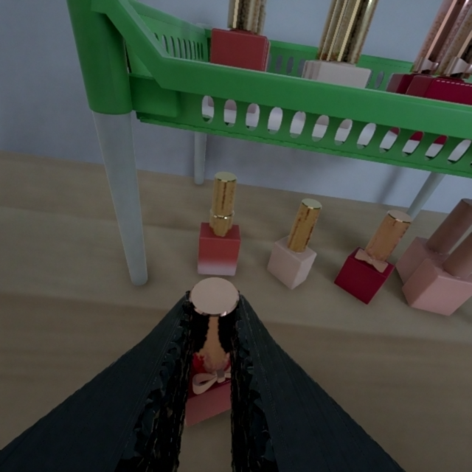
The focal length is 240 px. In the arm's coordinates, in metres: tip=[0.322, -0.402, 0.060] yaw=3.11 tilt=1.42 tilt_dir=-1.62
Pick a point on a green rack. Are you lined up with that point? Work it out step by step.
Green rack: at (151, 69)
Spot straight below the gripper: (210, 338)
Offset right in the image ≈ -0.033 m
Offset up in the image ≈ 0.054 m
Image right, in the arm's axes = (cos(yaw), sin(yaw)) = (cos(3.11), sin(3.11)) = (-1.000, 0.032)
Image up, in the arm's axes = (-sin(yaw), cos(yaw)) = (-0.032, -1.000)
Move = offset right * image right + offset up * image up = -0.033 * (-1.000, 0.032) + 0.054 * (-0.032, -1.000) = (0.031, -0.055) m
Target = tip + move = (0.322, -0.402) + (0.031, -0.055) = (0.353, -0.457) m
Length of the move = sqrt(0.031^2 + (-0.055)^2) = 0.063 m
Lined up (within 0.02 m)? 0.063 >= 0.02, so no
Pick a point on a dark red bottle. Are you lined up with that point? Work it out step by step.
Dark red bottle: at (356, 275)
Spot straight below the gripper: (210, 338)
Offset right in the image ≈ 0.114 m
Offset up in the image ≈ 0.073 m
Image right, in the arm's axes = (cos(yaw), sin(yaw)) = (cos(3.11), sin(3.11)) = (-1.000, 0.032)
Image up, in the arm's axes = (-sin(yaw), cos(yaw)) = (-0.032, -1.000)
Move = offset right * image right + offset up * image up = 0.114 * (-1.000, 0.032) + 0.073 * (-0.032, -1.000) = (-0.116, -0.069) m
Target = tip + move = (0.322, -0.402) + (-0.116, -0.069) = (0.206, -0.471) m
Length of the move = sqrt((-0.116)^2 + (-0.069)^2) = 0.135 m
Lined up (within 0.02 m)? 0.135 >= 0.02, so no
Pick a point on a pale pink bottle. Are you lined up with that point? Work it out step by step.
Pale pink bottle: at (293, 269)
Spot straight below the gripper: (210, 338)
Offset right in the image ≈ 0.062 m
Offset up in the image ≈ 0.073 m
Image right, in the arm's axes = (cos(yaw), sin(yaw)) = (cos(3.11), sin(3.11)) = (-1.000, 0.032)
Image up, in the arm's axes = (-sin(yaw), cos(yaw)) = (-0.032, -1.000)
Move = offset right * image right + offset up * image up = 0.062 * (-1.000, 0.032) + 0.073 * (-0.032, -1.000) = (-0.064, -0.071) m
Target = tip + move = (0.322, -0.402) + (-0.064, -0.071) = (0.258, -0.473) m
Length of the move = sqrt((-0.064)^2 + (-0.071)^2) = 0.096 m
Lined up (within 0.02 m)? 0.096 >= 0.02, so no
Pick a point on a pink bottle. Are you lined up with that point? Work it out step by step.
Pink bottle: at (431, 290)
Spot straight below the gripper: (210, 338)
Offset right in the image ≈ 0.169 m
Offset up in the image ≈ 0.059 m
Image right, in the arm's axes = (cos(yaw), sin(yaw)) = (cos(3.11), sin(3.11)) = (-1.000, 0.032)
Image up, in the arm's axes = (-sin(yaw), cos(yaw)) = (-0.032, -1.000)
Move = offset right * image right + offset up * image up = 0.169 * (-1.000, 0.032) + 0.059 * (-0.032, -1.000) = (-0.171, -0.054) m
Target = tip + move = (0.322, -0.402) + (-0.171, -0.054) = (0.151, -0.456) m
Length of the move = sqrt((-0.171)^2 + (-0.054)^2) = 0.179 m
Lined up (within 0.02 m)? 0.179 >= 0.02, so no
